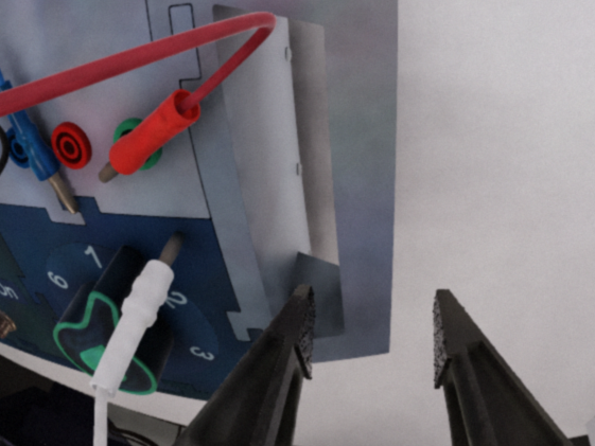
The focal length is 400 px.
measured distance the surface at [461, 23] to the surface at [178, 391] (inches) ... 8.0
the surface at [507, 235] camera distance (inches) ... 7.5
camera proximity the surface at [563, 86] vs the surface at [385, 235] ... surface at [385, 235]
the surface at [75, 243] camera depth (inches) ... 4.9
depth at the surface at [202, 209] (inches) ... 4.1
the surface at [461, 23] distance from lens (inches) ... 5.2
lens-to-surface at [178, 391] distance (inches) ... 7.0
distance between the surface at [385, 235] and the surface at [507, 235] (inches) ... 5.0
